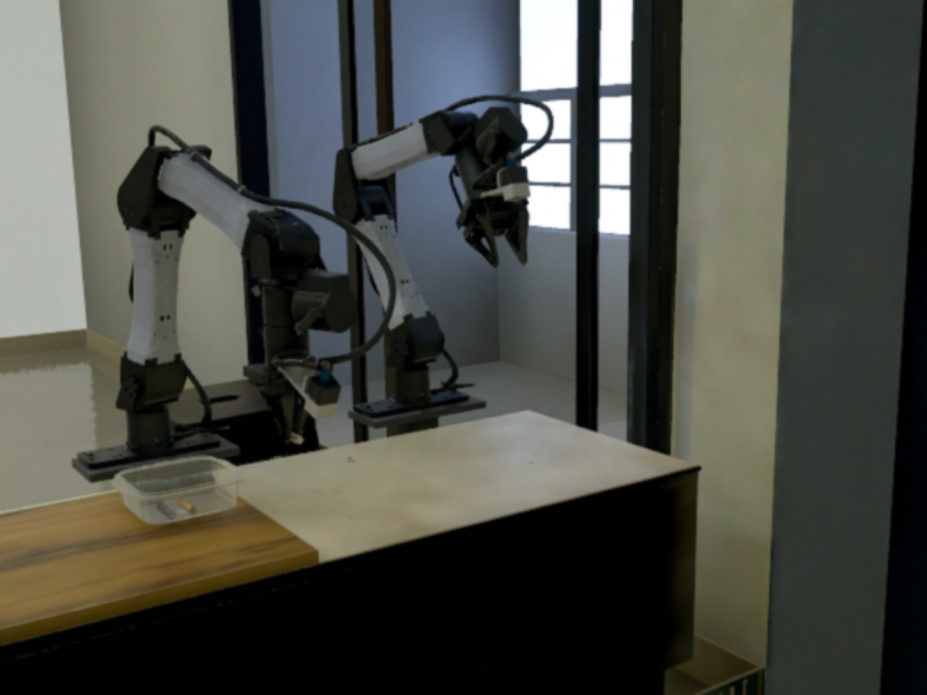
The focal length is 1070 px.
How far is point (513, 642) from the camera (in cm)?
138.4
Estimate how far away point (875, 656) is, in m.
1.511
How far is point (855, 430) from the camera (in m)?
1.493
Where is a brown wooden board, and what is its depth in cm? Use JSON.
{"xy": [67, 571], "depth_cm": 114.8}
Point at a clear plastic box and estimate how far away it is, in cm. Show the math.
Location: (157, 503)
Edge pixels: (123, 500), (243, 476)
Apparent size = √((243 - 123)² + (500 - 476)²) = 122 px
Physical size ≈ 14.9 cm
Distance from the camera = focal length · physical size / apparent size = 1070 · 14.9 / 122 = 130.7 cm
